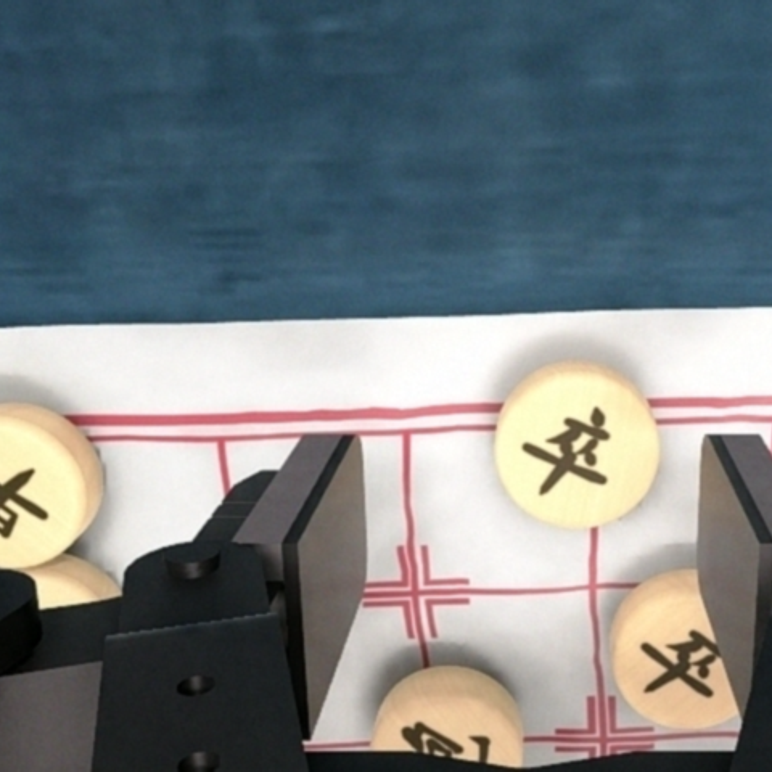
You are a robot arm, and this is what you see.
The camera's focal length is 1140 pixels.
From the jaws, how far left or right is pixel [719, 377]? Report lengths in inches.
1.2 in right.
Looking at the image, how far left or right of the fingertips is pixel [666, 436]? Report lengths in inches.
0.8 in right.
What's the approach-axis offset to pixel [512, 446] from the fingertips? Report lengths in inches.
Roughly 1.1 in.
How far away from the viewer does pixel [719, 377] sit? Report lengths in inches.
Roughly 7.1 in.
What's the depth to pixel [666, 436]? Report lengths in inches.
Roughly 7.2 in.
